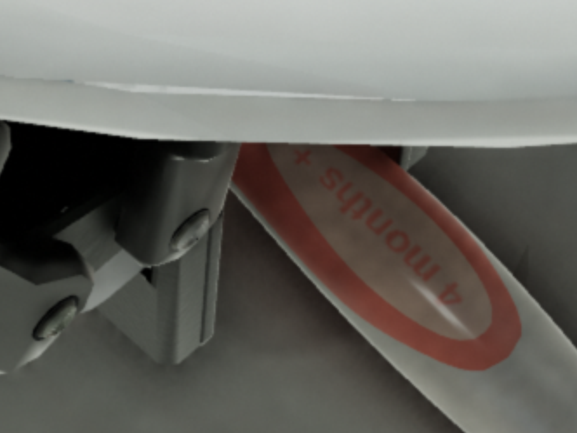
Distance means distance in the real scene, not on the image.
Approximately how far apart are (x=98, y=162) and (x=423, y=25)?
16.3 centimetres

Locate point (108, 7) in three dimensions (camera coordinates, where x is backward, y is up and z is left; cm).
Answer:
(-21.3, 1.2, 1.0)

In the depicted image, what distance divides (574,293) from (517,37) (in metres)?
0.225

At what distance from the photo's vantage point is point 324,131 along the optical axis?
0.222 metres

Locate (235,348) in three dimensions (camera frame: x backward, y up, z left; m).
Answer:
(-0.433, -0.015, 0.006)

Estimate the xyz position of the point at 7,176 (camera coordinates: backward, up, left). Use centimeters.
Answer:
(-37.0, 0.4, 2.7)

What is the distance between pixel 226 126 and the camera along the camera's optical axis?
0.727 ft

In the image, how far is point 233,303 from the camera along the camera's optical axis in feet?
1.429

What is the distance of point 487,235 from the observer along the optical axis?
1.444ft

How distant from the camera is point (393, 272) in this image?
41.9cm

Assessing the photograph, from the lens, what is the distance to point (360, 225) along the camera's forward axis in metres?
0.421

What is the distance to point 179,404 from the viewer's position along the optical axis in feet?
1.411

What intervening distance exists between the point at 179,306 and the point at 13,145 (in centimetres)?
4.0

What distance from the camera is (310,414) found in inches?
16.92

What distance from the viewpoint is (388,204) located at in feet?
1.384

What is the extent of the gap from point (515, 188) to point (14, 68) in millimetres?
230

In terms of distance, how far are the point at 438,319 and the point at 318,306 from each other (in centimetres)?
2.2
